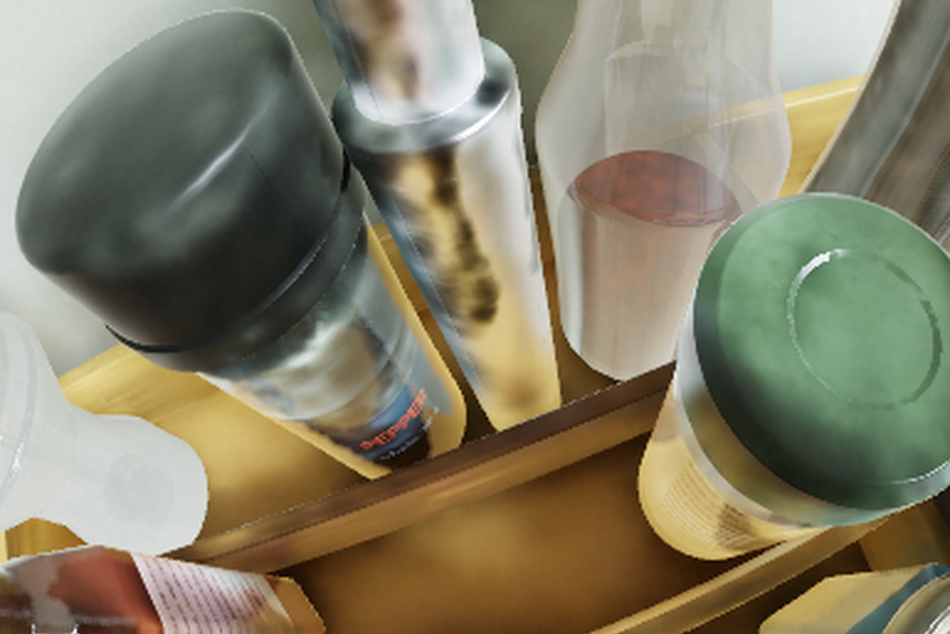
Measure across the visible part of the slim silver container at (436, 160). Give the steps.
Physical span ≈ 2.2 cm
Opposite edges: (368, 187), (520, 128)
Span in pixels = sqrt((520 - 368)^2 + (187 - 128)^2) = 163 px
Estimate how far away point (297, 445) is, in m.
0.18
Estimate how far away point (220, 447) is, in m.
0.18
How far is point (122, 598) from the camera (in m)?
0.08
